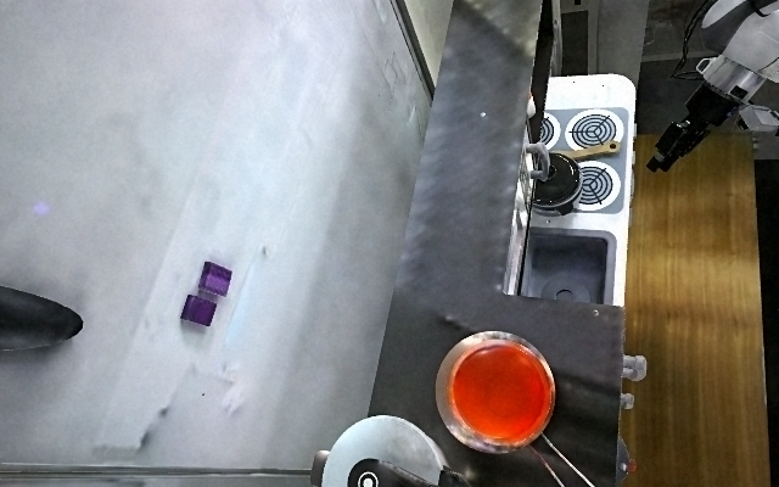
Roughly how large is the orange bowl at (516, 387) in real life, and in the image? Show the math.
Actual size ≈ 11.1 cm
Edges: (499, 339), (499, 445)
Size in pixels = 445 - 339 = 106 px
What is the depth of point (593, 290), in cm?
104.4
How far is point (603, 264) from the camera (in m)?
1.043
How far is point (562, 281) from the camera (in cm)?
107.1
